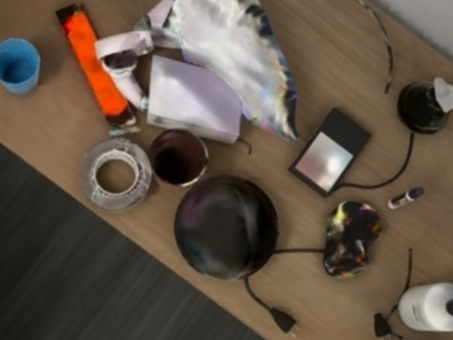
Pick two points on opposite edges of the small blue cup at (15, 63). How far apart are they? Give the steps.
Physical size ≈ 9.1 cm
Edges: (15, 38), (15, 93)
Size in the image = 93 - 38 = 55 px
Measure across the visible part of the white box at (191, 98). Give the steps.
Physical size ≈ 15.4 cm
Edges: (149, 88), (240, 111)
Size in the image = √((240 - 149)² + (111 - 88)²) = 94 px
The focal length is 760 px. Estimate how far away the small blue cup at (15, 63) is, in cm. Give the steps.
Depth = focal length × physical size / size in the image = 760 × 9.1 / 55 = 125.7 cm
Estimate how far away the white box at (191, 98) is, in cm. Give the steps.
Depth = focal length × physical size / size in the image = 760 × 15.4 / 94 = 124.5 cm
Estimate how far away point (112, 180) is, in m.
1.27
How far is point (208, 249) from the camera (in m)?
1.27
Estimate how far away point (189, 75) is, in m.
1.26
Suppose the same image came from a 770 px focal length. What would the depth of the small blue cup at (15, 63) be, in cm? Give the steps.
Depth = focal length × physical size / size in the image = 770 × 9.1 / 55 = 127.4 cm
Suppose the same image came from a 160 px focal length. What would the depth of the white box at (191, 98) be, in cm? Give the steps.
Depth = focal length × physical size / size in the image = 160 × 15.4 / 94 = 26.2 cm
